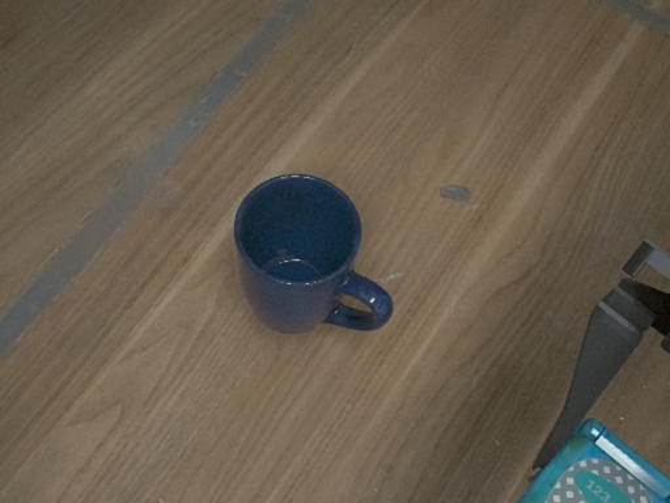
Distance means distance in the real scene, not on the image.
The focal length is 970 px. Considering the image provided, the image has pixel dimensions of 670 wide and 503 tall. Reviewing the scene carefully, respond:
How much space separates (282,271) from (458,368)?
150 mm

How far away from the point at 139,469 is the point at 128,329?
104mm

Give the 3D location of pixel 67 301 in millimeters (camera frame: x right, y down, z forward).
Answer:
(-196, 37, 710)

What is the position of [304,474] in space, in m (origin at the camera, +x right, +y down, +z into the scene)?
(-0.021, 0.153, 0.665)

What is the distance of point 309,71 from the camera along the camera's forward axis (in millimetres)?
825

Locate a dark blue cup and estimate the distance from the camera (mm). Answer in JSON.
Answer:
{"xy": [306, 216], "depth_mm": 695}

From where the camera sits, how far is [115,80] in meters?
0.80

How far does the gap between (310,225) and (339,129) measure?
129 millimetres

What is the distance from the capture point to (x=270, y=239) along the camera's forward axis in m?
0.71

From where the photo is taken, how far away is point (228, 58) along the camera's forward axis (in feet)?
2.71

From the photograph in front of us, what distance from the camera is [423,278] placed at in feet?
2.44

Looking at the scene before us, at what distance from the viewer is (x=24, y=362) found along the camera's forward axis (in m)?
0.69

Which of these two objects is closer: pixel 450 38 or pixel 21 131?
pixel 21 131

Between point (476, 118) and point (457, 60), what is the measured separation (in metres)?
0.06

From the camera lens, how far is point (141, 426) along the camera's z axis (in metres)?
0.67

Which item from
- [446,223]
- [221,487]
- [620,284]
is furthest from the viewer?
[446,223]

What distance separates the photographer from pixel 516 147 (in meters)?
0.81

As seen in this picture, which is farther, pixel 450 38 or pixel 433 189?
pixel 450 38
